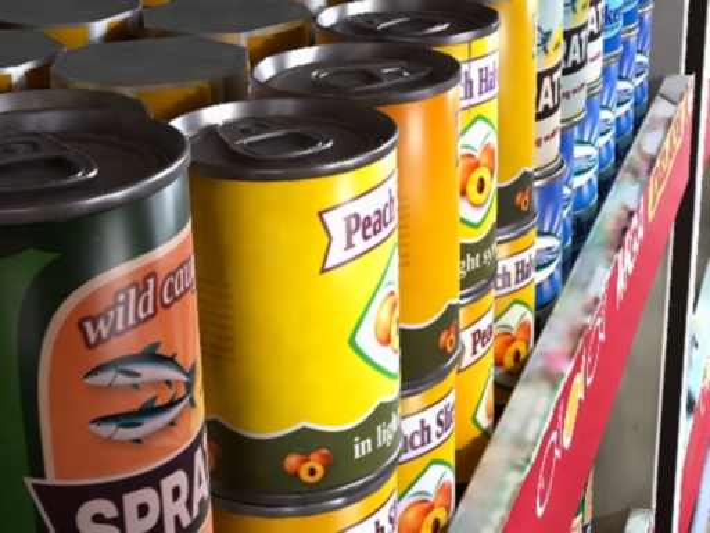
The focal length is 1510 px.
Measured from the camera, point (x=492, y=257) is 18 inches away.
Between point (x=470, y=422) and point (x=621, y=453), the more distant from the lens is point (x=621, y=453).
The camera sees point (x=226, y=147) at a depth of 13 inches.
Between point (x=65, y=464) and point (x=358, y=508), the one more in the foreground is point (x=65, y=464).
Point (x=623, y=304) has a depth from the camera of 24 inches.
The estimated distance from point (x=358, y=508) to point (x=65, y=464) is 4 inches.
